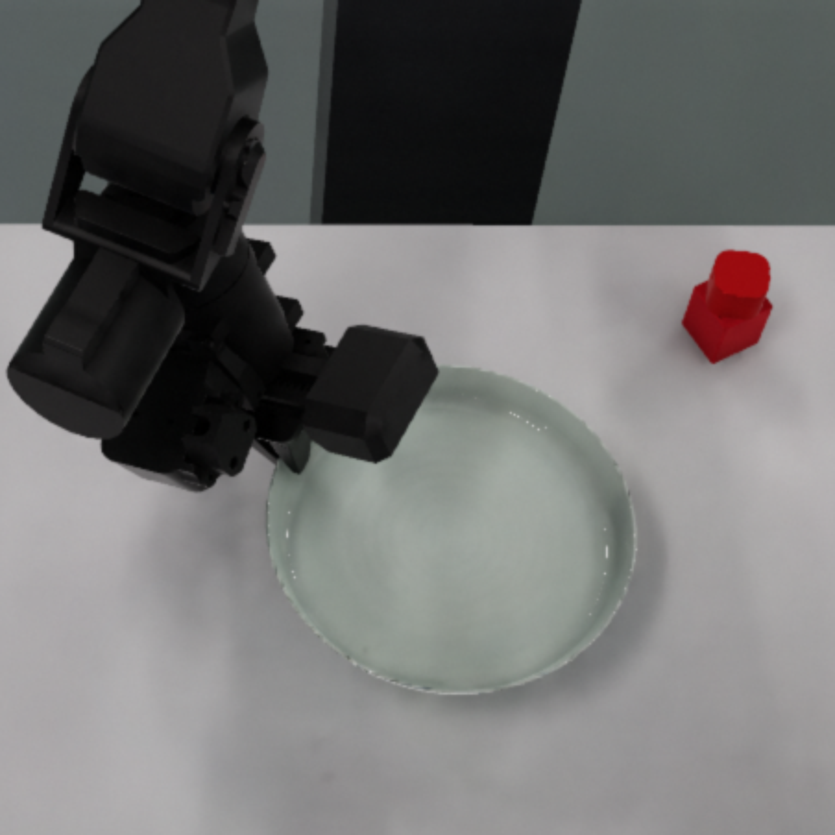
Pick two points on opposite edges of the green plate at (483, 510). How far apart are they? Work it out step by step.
Real size ~ 17.9 cm
Edge pixels: (308, 627), (609, 450)
Apparent size = sqrt((609 - 308)**2 + (627 - 450)**2) = 349 px
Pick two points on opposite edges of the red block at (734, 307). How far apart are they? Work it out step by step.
Real size ~ 4.2 cm
Edge pixels: (693, 293), (766, 319)
Apparent size = sqrt((766 - 693)**2 + (319 - 293)**2) = 77 px
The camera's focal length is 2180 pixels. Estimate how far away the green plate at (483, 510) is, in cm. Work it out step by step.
Distance from the camera = focal length * real size / apparent size = 2180 * 17.9 / 349 = 111.8 cm
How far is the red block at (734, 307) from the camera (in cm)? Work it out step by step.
Distance from the camera = focal length * real size / apparent size = 2180 * 4.2 / 77 = 118.9 cm
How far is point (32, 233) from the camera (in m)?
1.243
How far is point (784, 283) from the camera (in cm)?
121.3
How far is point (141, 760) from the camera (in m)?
1.087
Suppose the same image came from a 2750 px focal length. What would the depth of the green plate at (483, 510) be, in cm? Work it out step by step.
Distance from the camera = focal length * real size / apparent size = 2750 * 17.9 / 349 = 141.0 cm
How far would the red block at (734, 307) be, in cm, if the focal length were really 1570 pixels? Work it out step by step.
Distance from the camera = focal length * real size / apparent size = 1570 * 4.2 / 77 = 85.6 cm
